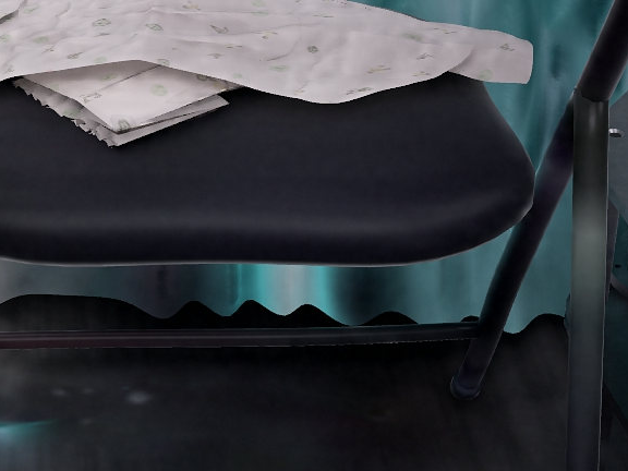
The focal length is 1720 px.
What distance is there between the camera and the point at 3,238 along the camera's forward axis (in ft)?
3.588

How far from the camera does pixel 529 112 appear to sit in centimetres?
153.3

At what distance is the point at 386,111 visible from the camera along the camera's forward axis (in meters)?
1.201

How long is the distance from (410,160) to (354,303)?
449 mm

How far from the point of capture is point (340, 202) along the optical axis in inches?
43.52

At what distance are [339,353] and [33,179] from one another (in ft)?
2.009

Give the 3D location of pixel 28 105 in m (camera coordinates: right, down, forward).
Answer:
(-0.199, -0.091, 1.201)

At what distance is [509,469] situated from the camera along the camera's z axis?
152.6 cm

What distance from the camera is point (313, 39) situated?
124.7 centimetres

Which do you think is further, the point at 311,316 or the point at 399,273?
the point at 311,316

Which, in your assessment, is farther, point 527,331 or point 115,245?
point 527,331

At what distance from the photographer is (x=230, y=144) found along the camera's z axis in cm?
115.9

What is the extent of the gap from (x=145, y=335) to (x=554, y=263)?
15.37 inches

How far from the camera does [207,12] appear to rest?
124.8cm

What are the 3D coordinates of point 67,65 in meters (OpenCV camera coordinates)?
(-0.168, -0.116, 1.172)

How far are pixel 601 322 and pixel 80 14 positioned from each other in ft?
1.461

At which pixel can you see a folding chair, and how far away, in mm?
(414, 142), 1164 mm
